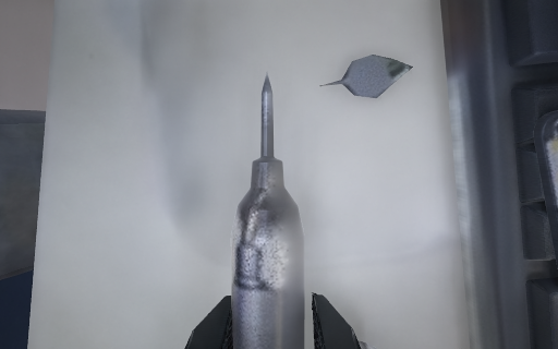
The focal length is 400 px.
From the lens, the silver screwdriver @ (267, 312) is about 10 centimetres away.
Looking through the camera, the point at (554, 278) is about 13 centimetres away.
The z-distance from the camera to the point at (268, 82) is 10 centimetres.
